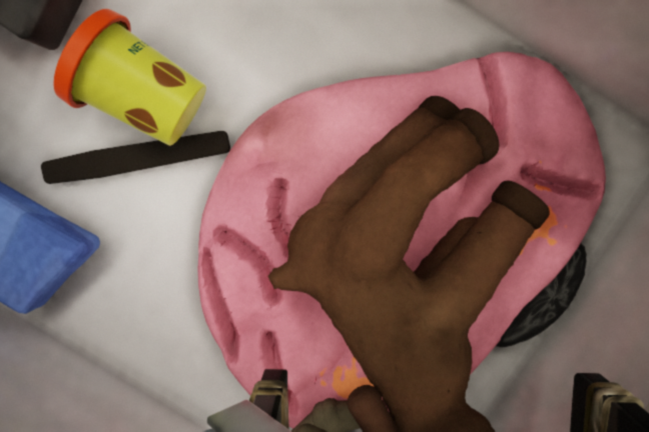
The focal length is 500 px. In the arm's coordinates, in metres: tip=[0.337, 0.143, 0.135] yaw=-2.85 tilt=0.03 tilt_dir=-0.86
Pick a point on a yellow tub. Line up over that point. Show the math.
Yellow tub: pixel (137, 85)
Spot straight below the gripper: (404, 335)
Error right in the picture ≈ -0.122 m
Error up in the picture ≈ 0.107 m
Picture right, in the arm's axes = (cos(yaw), sin(yaw)) = (cos(-2.85), sin(-2.85)) = (-0.958, -0.287)
Picture up, in the arm's axes = (-sin(yaw), cos(yaw)) = (0.287, -0.958)
Move = error right · picture right + error up · picture up = -0.122 · (-0.958, -0.287) + 0.107 · (0.287, -0.958) = (0.148, -0.067) m
Target = tip + move = (0.337, 0.143) + (0.148, -0.067) = (0.485, 0.076) m
Distance to move = √(0.148² + (-0.067)²) = 0.162 m
Lined up before moving (within 0.02 m)? 0.162 ≥ 0.02, so no
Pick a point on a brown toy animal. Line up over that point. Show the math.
Brown toy animal: pixel (358, 266)
Spot straight below the gripper: (404, 335)
Error right in the picture ≈ -0.020 m
Error up in the picture ≈ 0.030 m
Picture right, in the arm's axes = (cos(yaw), sin(yaw)) = (cos(-2.85), sin(-2.85)) = (-0.958, -0.287)
Picture up, in the arm's axes = (-sin(yaw), cos(yaw)) = (0.287, -0.958)
Move = error right · picture right + error up · picture up = -0.020 · (-0.958, -0.287) + 0.030 · (0.287, -0.958) = (0.028, -0.023) m
Target = tip + move = (0.337, 0.143) + (0.028, -0.023) = (0.365, 0.120) m
Distance to move = √(0.028² + (-0.023)²) = 0.036 m
Lined up before moving (within 0.02 m)? 0.036 ≥ 0.02, so no
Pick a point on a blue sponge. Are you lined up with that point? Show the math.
Blue sponge: pixel (1, 263)
Spot straight below the gripper: (404, 335)
Error right in the picture ≈ -0.203 m
Error up in the picture ≈ 0.018 m
Picture right, in the arm's axes = (cos(yaw), sin(yaw)) = (cos(-2.85), sin(-2.85)) = (-0.958, -0.287)
Picture up, in the arm's axes = (-sin(yaw), cos(yaw)) = (0.287, -0.958)
Move = error right · picture right + error up · picture up = -0.203 · (-0.958, -0.287) + 0.018 · (0.287, -0.958) = (0.200, 0.041) m
Target = tip + move = (0.337, 0.143) + (0.200, 0.041) = (0.537, 0.184) m
Distance to move = √(0.200² + 0.041²) = 0.204 m
Lined up (within 0.02 m)? 0.204 ≥ 0.02, so no
